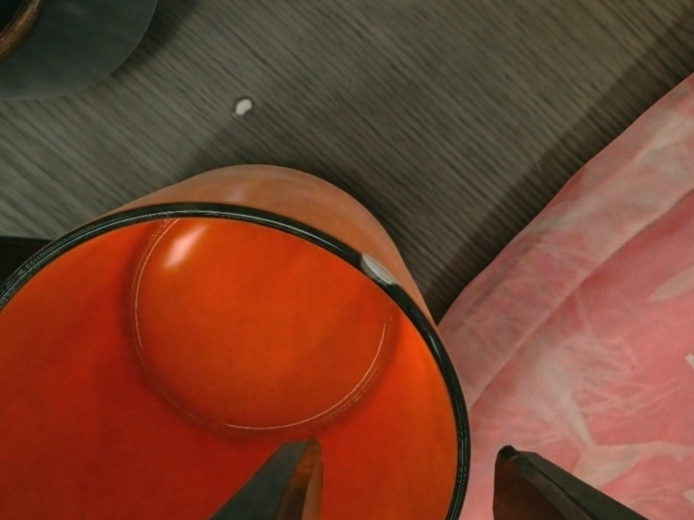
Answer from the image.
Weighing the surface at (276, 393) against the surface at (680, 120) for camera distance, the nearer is the surface at (680, 120).
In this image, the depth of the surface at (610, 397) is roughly 6.7 inches.
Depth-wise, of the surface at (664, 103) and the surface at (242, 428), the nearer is the surface at (664, 103).
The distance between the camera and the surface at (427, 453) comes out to 5.8 inches.
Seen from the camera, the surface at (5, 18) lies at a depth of 7.3 inches.
